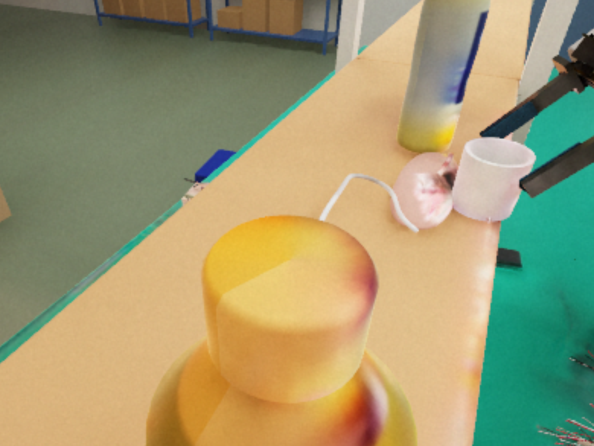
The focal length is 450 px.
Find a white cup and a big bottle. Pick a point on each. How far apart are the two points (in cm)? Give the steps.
White cup: at (483, 181), depth ~ 43.0 cm
Big bottle: at (442, 17), depth ~ 46.9 cm
Difference in the image plane ~ 17.9 cm
Depth difference = 46.9 - 43.0 = 3.9 cm
Distance = sqrt(difference in the image plane**2 + depth difference**2) = sqrt(17.9**2 + 3.9**2) = 18.3 cm
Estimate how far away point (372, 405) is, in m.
0.101
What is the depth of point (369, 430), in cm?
9.8
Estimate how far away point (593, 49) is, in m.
0.370
